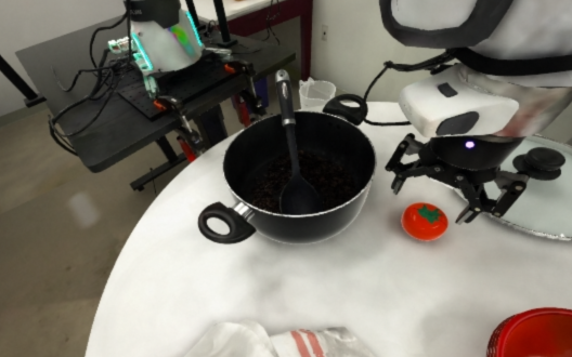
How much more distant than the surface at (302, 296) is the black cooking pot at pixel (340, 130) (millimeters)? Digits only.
122
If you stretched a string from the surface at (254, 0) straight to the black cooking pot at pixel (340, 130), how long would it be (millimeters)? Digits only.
1591
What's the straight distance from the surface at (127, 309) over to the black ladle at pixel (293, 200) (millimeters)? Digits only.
321
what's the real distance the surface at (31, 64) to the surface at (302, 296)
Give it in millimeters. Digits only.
1304
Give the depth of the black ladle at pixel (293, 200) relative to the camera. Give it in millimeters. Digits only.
434
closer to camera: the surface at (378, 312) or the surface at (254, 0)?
surface at (378, 312)
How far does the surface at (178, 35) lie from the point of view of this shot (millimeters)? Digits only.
551
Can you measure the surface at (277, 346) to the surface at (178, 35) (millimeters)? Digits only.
649
